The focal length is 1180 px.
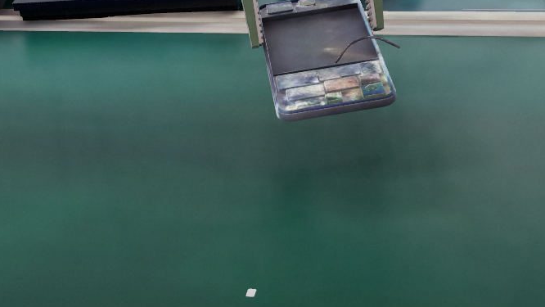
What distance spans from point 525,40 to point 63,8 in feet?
1.300

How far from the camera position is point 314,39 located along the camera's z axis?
818 mm

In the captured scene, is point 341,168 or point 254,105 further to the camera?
point 254,105

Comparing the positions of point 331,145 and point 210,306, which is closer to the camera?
point 210,306

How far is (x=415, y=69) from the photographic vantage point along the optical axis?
90.0 centimetres

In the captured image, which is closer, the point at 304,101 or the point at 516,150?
the point at 304,101

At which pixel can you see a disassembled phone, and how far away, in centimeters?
(304,53), 80.2 centimeters

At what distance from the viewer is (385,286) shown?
0.687m

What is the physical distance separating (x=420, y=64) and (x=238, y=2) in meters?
0.188

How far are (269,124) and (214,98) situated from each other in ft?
0.204

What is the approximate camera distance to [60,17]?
1041 millimetres

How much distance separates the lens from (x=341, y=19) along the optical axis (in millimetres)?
841

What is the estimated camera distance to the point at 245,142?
0.839m

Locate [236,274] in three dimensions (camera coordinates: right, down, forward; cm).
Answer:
(-2.2, 7.3, 71.2)

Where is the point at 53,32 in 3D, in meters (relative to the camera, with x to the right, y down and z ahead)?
(-0.190, -0.105, 1.026)

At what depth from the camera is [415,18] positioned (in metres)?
0.967

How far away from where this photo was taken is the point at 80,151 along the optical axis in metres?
0.853

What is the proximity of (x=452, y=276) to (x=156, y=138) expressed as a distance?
0.265 meters
